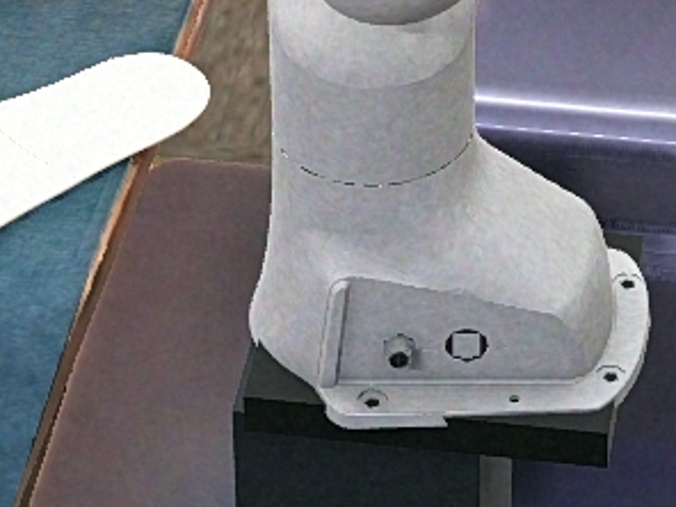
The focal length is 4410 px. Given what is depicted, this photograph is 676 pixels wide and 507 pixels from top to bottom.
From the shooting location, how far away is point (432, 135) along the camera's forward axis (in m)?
2.352

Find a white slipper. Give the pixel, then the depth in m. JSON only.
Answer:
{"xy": [103, 115], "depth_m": 2.657}

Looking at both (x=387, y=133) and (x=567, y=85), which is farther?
(x=567, y=85)

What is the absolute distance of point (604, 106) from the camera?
262.0cm

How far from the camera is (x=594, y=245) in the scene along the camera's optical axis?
244.3cm

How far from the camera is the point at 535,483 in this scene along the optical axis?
9.080 feet

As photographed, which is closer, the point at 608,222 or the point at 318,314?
the point at 318,314

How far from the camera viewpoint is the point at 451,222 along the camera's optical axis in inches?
93.96

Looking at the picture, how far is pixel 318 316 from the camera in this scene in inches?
94.89

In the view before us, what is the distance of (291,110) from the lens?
235.6cm

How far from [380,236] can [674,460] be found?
0.423m

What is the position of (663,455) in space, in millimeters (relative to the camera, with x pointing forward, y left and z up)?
(2735, -202, -125)

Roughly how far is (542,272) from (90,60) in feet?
1.386

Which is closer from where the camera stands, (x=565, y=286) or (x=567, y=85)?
(x=565, y=286)

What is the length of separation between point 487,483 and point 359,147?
0.851 ft

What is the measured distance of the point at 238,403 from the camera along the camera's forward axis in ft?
8.099

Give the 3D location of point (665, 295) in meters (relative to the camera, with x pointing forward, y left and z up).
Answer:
(2.652, -0.197, -0.025)
